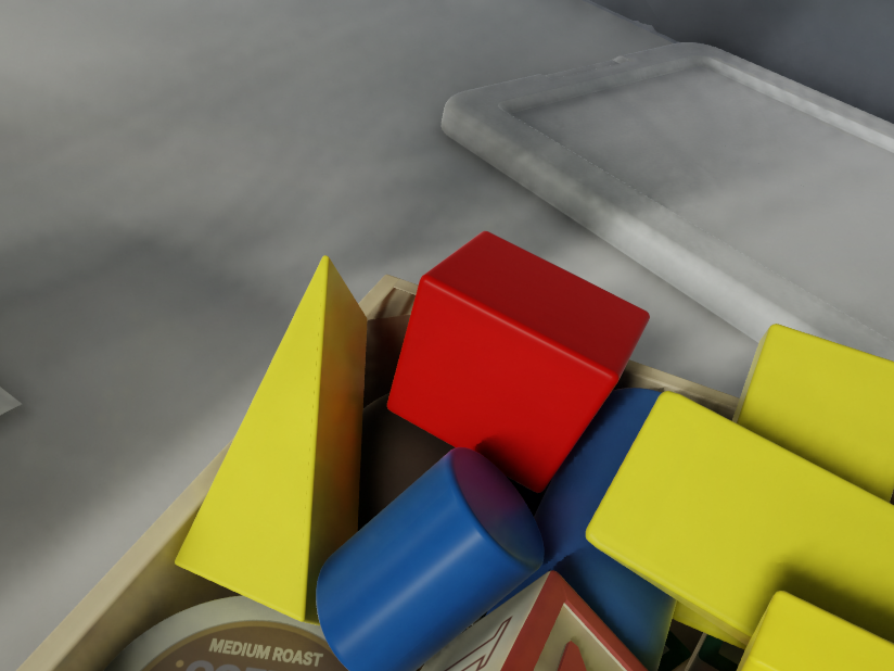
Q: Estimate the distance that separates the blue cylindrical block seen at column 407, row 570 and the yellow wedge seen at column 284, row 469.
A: That's roughly 31 millimetres.
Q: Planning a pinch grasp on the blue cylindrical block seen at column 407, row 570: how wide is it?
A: 23 millimetres wide.
